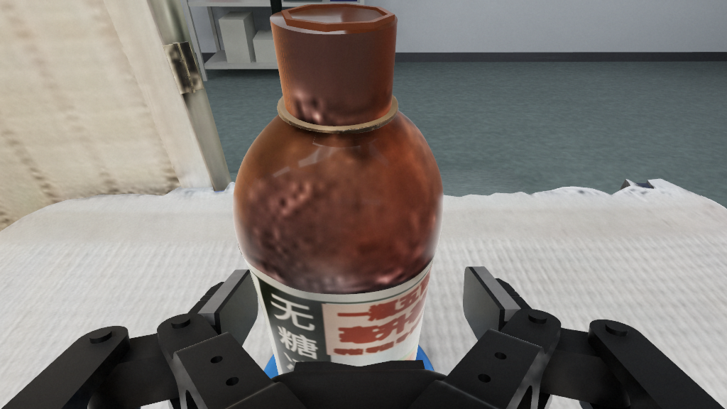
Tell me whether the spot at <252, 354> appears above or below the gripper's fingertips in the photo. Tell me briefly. In the photo, the spot at <252, 354> is below the gripper's fingertips.
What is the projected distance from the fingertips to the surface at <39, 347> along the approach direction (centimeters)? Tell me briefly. I'd say 6.6cm.
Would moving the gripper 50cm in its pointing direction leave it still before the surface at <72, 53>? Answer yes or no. no
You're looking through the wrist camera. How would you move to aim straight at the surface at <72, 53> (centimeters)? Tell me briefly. Just 24.3cm left and 12.4cm up.
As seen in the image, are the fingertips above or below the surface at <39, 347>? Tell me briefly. The fingertips appear above the surface at <39, 347> in the image.
